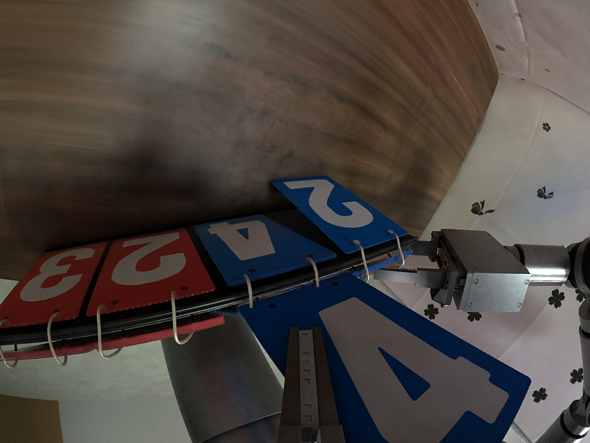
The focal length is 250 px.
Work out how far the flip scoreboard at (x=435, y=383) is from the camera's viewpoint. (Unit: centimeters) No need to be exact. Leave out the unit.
8

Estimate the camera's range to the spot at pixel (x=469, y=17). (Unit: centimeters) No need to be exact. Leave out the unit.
27

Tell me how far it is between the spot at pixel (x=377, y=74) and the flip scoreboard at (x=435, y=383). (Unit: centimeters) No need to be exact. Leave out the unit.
32

